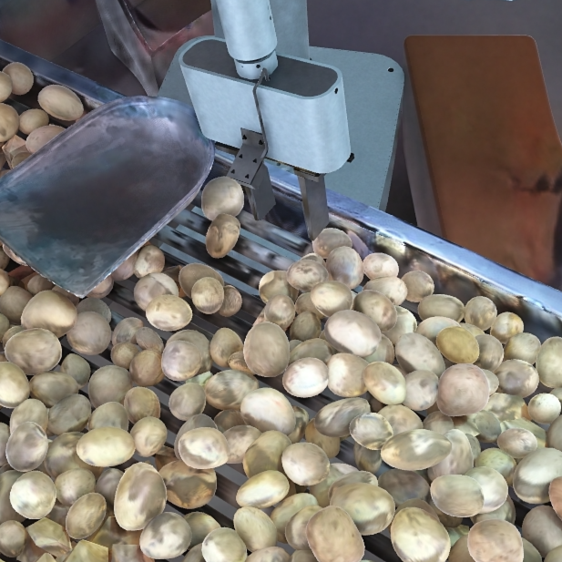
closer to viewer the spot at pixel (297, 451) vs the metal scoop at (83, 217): The spot at pixel (297, 451)
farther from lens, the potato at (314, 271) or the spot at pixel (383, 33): The spot at pixel (383, 33)
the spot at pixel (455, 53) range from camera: 187.3cm
